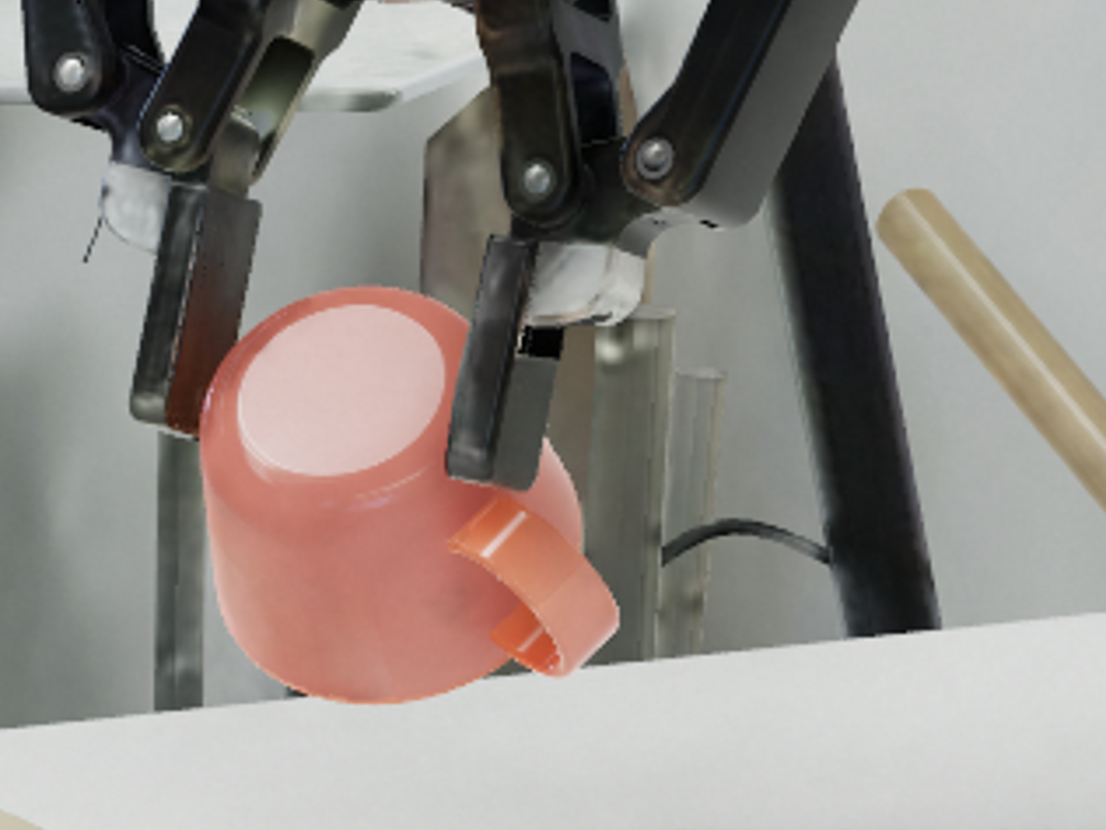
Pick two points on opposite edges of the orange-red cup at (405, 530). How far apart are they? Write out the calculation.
Actual size ≈ 6.3 cm
Edge pixels: (368, 287), (431, 696)
Size in pixels = √((431 − 368)² + (696 − 287)²) = 414 px
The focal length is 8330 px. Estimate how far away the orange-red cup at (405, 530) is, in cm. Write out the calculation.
Distance = focal length × actual size / size in pixels = 8330 × 6.3 / 414 = 126.8 cm
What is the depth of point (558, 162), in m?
1.235
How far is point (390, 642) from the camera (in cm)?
126.0
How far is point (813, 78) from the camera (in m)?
1.245
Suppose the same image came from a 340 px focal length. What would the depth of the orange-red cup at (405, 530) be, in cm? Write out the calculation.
Distance = focal length × actual size / size in pixels = 340 × 6.3 / 414 = 5.2 cm
